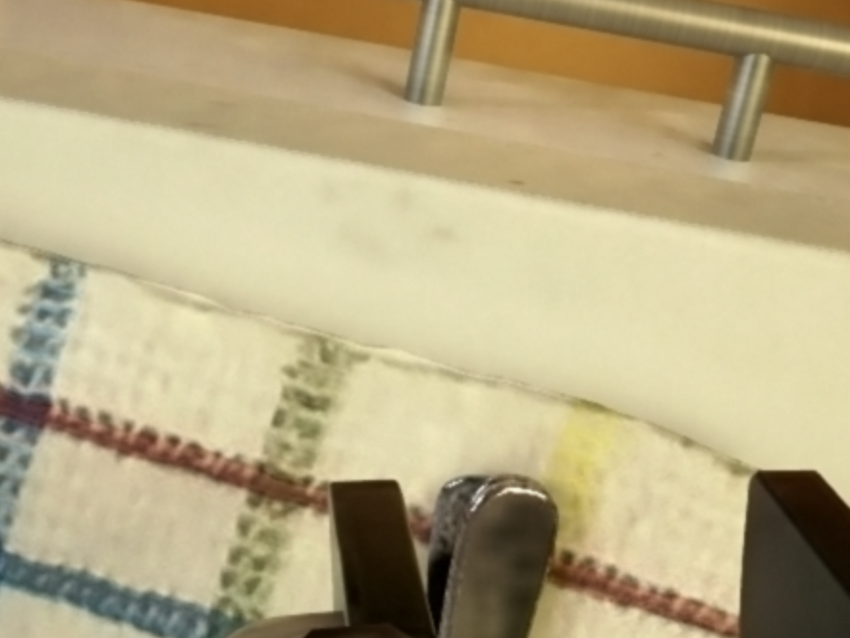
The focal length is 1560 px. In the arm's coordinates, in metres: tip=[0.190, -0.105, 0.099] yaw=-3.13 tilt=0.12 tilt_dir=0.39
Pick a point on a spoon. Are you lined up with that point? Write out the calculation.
Spoon: pixel (523, 531)
Where the gripper would land: (530, 310)
Offset right in the image ≈ 0.000 m
Offset up in the image ≈ -0.034 m
Image right, in the arm's axes = (cos(yaw), sin(yaw)) = (cos(-3.13), sin(-3.13)) = (-1.000, -0.012)
Image up, in the arm's axes = (-sin(yaw), cos(yaw)) = (0.012, -1.000)
Move = offset right × image right + offset up × image up = 0.000 × (-1.000, -0.012) + (-0.034) × (0.012, -1.000) = (0.000, 0.034) m
New position = tip + move = (0.190, -0.105) + (0.000, 0.034) = (0.190, -0.071) m
Distance to move = √(0.000² + 0.034²) = 0.034 m
Lined up (within 0.02 m)? 0.034 ≥ 0.02, so no
